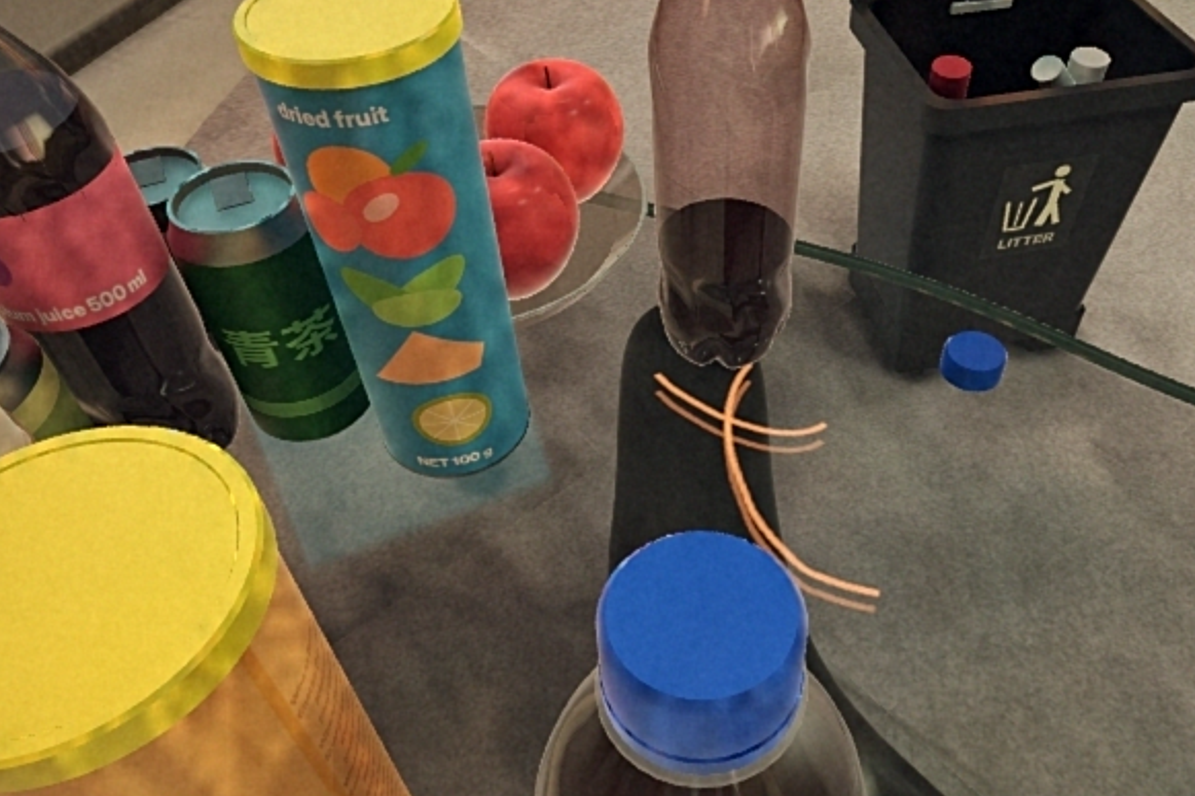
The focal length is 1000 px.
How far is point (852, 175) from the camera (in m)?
1.271
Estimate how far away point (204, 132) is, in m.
1.382
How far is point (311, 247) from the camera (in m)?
0.398
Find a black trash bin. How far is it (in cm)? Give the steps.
Position in the image: (1035, 196)
Edges: (864, 56), (1153, 164)
Apparent size = sqrt((1153 - 864)^2 + (164 - 56)^2) = 309 px
Actual size ≈ 26.6 cm
Distance from the camera = focal length * actual size / apparent size = 1000 * 26.6 / 309 = 86.1 cm
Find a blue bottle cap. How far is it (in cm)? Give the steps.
Position in the image: (978, 369)
Edges: (942, 352), (1003, 369)
Apparent size = sqrt((1003 - 942)^2 + (369 - 352)^2) = 63 px
Actual size ≈ 2.9 cm
Distance from the camera = focal length * actual size / apparent size = 1000 * 2.9 / 63 = 46.0 cm
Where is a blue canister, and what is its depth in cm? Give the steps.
Position in the image: (414, 241)
Edges: (315, 248), (486, 185)
Apparent size = sqrt((486 - 315)^2 + (248 - 185)^2) = 182 px
Actual size ≈ 6.6 cm
Distance from the camera = focal length * actual size / apparent size = 1000 * 6.6 / 182 = 36.3 cm
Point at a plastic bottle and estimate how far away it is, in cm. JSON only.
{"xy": [702, 38], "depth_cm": 36.1}
